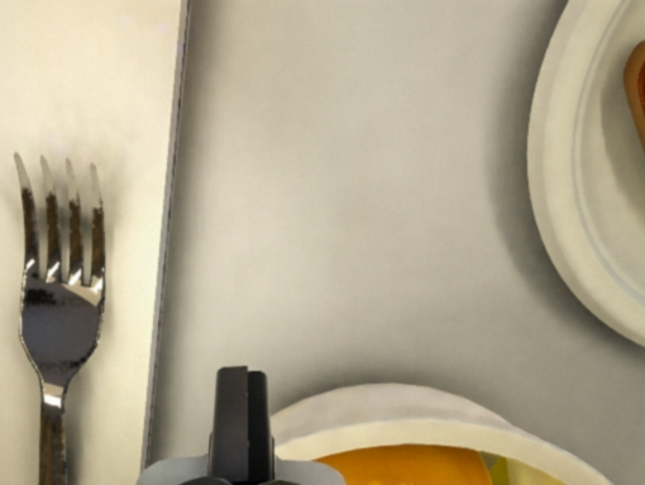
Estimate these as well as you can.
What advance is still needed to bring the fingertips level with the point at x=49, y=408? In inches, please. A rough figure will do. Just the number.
2
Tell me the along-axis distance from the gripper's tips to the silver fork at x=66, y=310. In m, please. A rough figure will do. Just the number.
0.06
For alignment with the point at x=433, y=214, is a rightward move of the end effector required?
yes
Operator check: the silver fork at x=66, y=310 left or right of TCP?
left
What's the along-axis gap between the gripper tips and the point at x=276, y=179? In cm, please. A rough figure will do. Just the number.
8
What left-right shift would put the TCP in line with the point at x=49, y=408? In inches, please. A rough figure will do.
left 2
